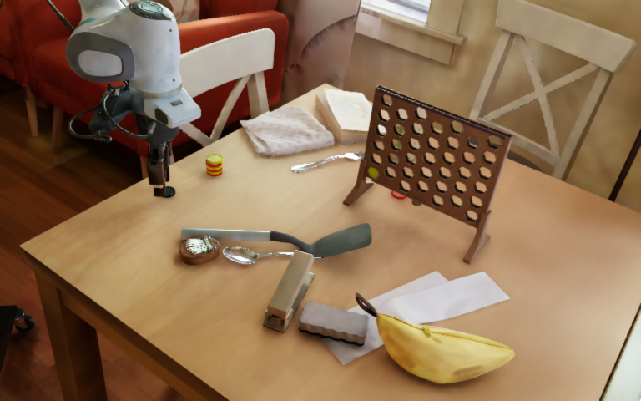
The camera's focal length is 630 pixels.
In terms of distance to the camera, between the white chair located at (207, 58) and the paper strip located at (434, 298) the larger belongs to the white chair.
The range from the camera to the white cloth napkin located at (296, 119) is one hundred forty-four centimetres.
The front-to-back separation from the yellow pouch located at (443, 355) back to the spatula located at (360, 232) is twenty-two centimetres.
The estimated depth of point (244, 254) from the camera is one hundred ten centimetres.
From the viewpoint of this photo, the paperback book located at (352, 124) is one hundred forty-four centimetres away.
The estimated depth of the brown game board located at (496, 167) from the camera is one hundred seven centimetres.
In camera coordinates, point (305, 208) has a depth of one hundred twenty-three centimetres.
The camera sees point (79, 89) at a depth of two hundred twenty-four centimetres.
